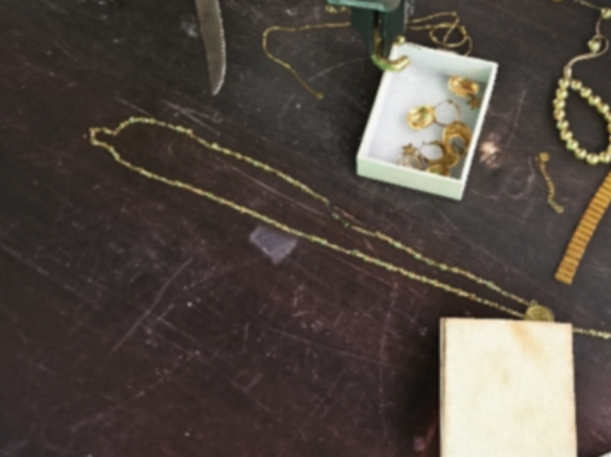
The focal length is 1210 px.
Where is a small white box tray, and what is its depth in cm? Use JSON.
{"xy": [383, 123], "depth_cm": 74.8}
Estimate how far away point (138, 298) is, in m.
0.71
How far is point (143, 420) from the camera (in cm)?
67.2
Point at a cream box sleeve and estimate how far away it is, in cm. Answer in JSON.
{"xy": [534, 420], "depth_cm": 62.9}
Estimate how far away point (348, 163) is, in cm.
73.9
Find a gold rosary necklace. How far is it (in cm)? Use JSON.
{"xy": [536, 316], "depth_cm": 68.5}
